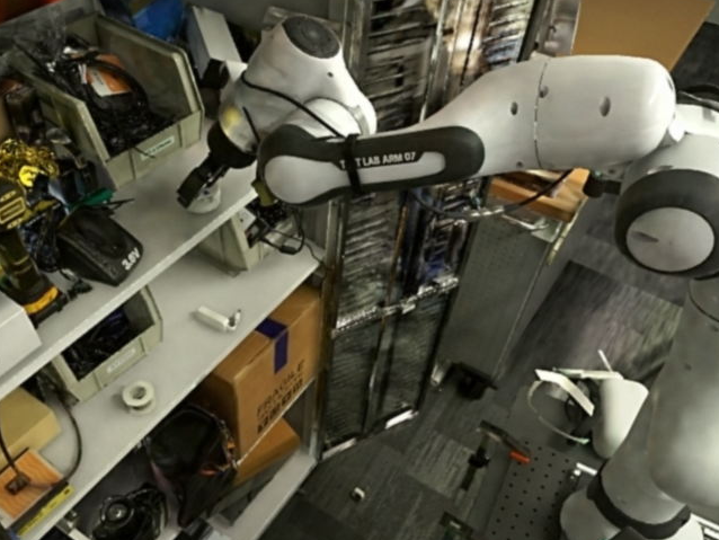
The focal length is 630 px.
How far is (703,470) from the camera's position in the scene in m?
0.726

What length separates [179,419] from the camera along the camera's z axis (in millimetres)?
1280

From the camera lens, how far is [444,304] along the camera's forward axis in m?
1.783

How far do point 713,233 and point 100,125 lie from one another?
2.860 ft

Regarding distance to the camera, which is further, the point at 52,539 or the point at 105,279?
the point at 52,539

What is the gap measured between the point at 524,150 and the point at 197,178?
434mm

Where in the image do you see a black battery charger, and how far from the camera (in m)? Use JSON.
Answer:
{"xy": [100, 248], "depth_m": 0.856}

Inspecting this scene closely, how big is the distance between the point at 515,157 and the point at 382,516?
168.7 centimetres

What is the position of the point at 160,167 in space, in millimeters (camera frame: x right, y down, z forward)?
(-339, -173, 1058)

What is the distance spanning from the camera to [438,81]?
1215 mm

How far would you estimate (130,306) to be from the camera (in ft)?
3.668

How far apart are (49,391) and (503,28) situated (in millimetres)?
1063

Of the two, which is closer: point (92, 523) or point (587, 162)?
point (587, 162)

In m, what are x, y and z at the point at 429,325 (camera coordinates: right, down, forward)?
(0.195, 0.160, 1.813)

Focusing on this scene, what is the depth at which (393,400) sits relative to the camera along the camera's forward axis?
201.2cm

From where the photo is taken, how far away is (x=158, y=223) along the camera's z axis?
954mm

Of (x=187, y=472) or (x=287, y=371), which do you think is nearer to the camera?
(x=187, y=472)

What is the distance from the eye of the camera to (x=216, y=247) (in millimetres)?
1332

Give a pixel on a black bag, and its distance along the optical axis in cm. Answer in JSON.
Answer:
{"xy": [206, 452], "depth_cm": 125.8}
